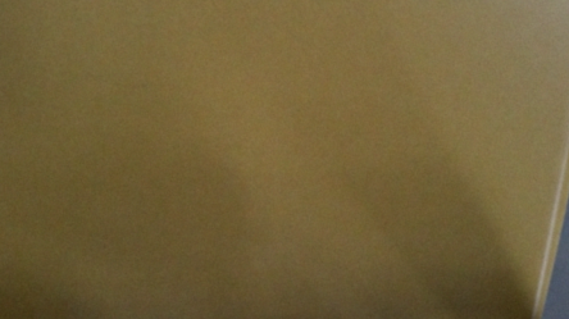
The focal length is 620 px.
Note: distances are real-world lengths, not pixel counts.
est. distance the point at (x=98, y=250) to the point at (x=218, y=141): 2.2 cm
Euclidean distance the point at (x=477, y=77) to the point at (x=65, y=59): 4.3 cm
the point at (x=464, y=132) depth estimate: 6.9 cm
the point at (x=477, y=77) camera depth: 6.5 cm
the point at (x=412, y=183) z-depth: 7.2 cm
